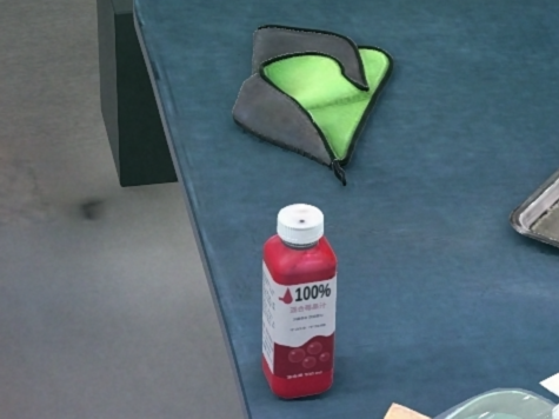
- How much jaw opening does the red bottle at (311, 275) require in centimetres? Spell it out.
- Seven centimetres
